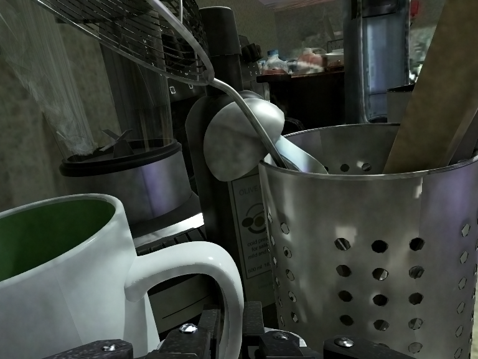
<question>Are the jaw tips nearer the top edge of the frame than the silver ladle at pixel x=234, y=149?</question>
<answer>No.</answer>
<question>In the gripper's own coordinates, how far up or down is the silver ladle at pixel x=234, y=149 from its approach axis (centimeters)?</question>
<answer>Move the gripper 8.2 cm up.</answer>
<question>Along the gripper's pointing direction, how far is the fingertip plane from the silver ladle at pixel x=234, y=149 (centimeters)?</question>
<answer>That'd be 3.7 cm.</answer>
